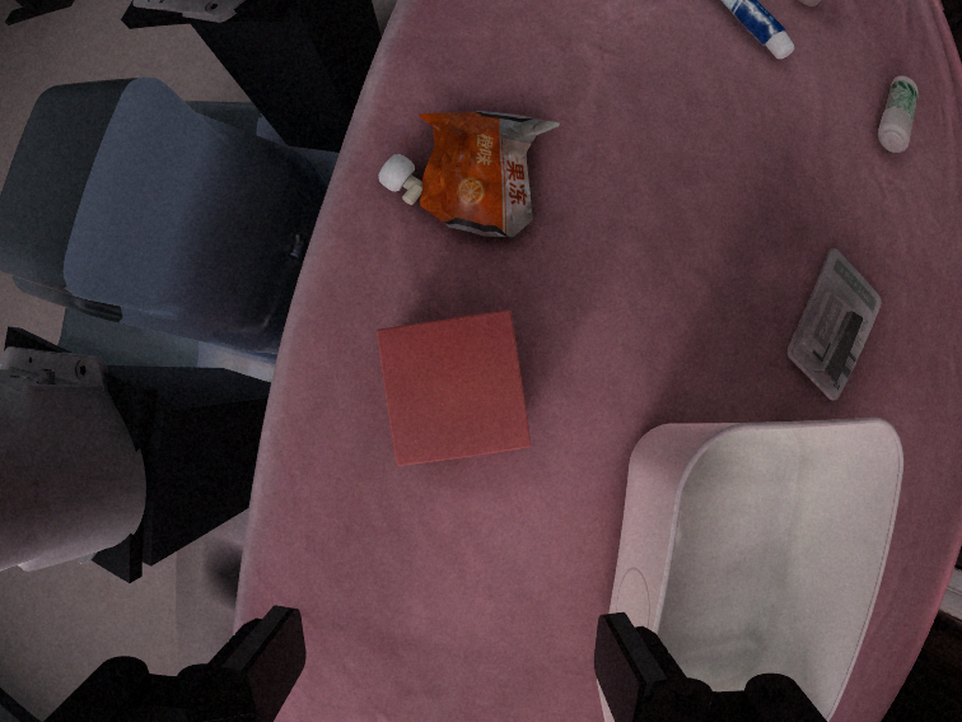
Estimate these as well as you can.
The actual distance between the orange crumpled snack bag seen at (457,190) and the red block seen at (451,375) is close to 12.1 centimetres.
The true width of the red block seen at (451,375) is 7.1 centimetres.
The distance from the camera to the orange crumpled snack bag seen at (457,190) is 29.4 centimetres.
